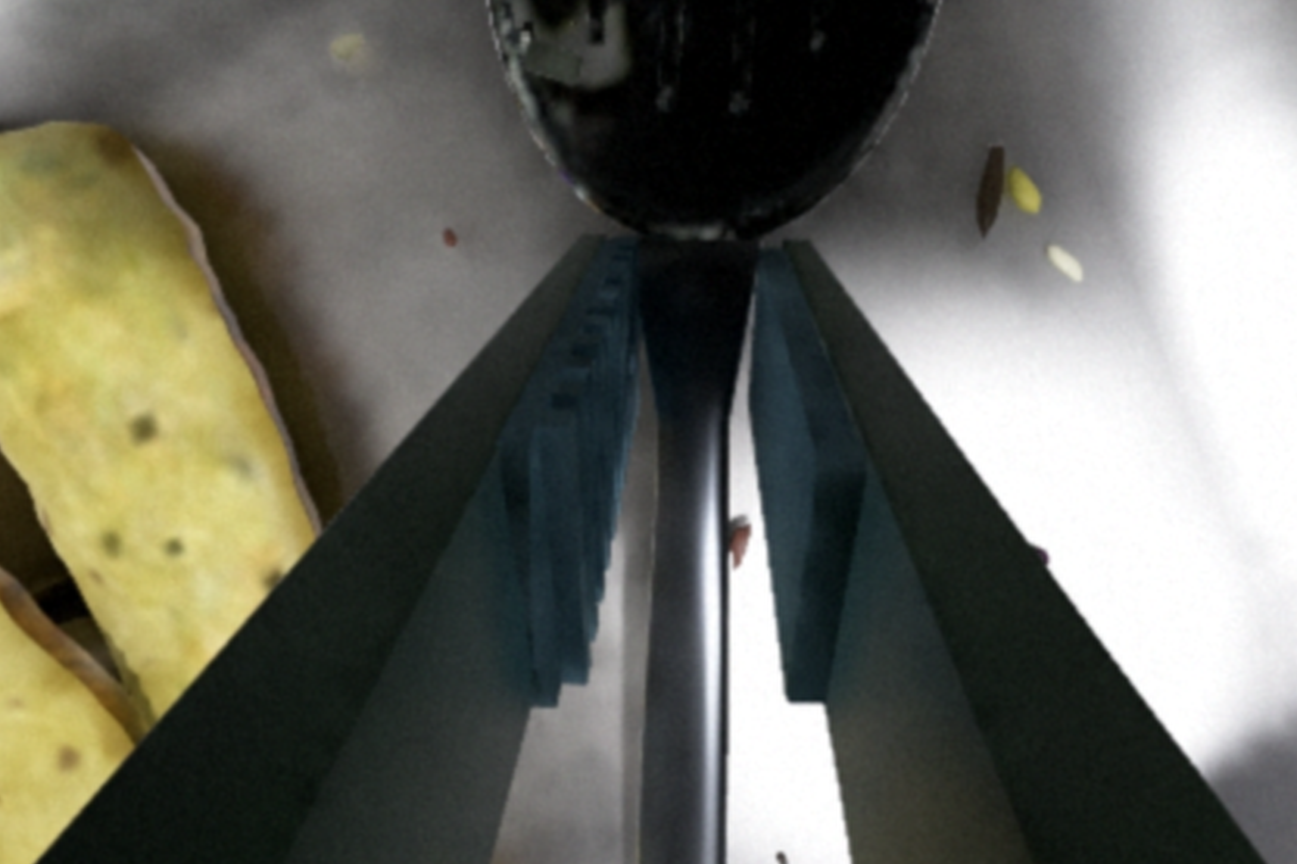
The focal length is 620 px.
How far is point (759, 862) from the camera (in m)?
0.128
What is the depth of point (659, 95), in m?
0.085
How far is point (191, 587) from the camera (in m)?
0.111
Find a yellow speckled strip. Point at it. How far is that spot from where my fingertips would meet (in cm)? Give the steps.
Where the fingertips would meet: pixel (692, 325), depth ≈ 8.3 cm
Yellow speckled strip: pixel (123, 394), depth ≈ 10.7 cm
Forward = object depth - fingertip depth = 10.7 - 8.3 = 2.4 cm
Right of the fingertips ≈ -9.7 cm
Down from the fingertips ≈ 1.1 cm
Total distance = sqrt(forward^2 + right^2 + down^2) = sqrt(2.4^2 + (-9.7)^2 + 1.1^2) = 10.1 cm
